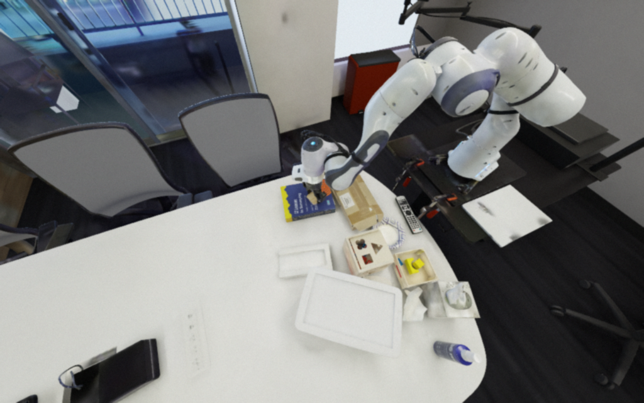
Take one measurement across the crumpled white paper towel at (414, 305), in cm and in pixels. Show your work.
Actual size ≈ 12.6 cm
Edges: (414, 321), (416, 287)
Size in pixels = sqrt((416 - 414)^2 + (321 - 287)^2) = 34 px
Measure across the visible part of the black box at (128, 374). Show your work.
Actual size ≈ 13.2 cm
Edges: (117, 352), (137, 390)
Size in pixels = sqrt((137 - 117)^2 + (390 - 352)^2) = 43 px
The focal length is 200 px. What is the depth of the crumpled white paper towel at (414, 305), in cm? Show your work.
Depth = focal length * actual size / size in pixels = 200 * 12.6 / 34 = 74.1 cm
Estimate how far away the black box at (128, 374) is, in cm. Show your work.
Depth = focal length * actual size / size in pixels = 200 * 13.2 / 43 = 61.4 cm
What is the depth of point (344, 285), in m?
0.698
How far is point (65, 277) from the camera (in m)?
0.798
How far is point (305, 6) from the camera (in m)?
1.515
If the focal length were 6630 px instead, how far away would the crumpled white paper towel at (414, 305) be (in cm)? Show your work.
Depth = focal length * actual size / size in pixels = 6630 * 12.6 / 34 = 2457.0 cm
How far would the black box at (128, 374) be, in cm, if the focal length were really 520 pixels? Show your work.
Depth = focal length * actual size / size in pixels = 520 * 13.2 / 43 = 159.6 cm
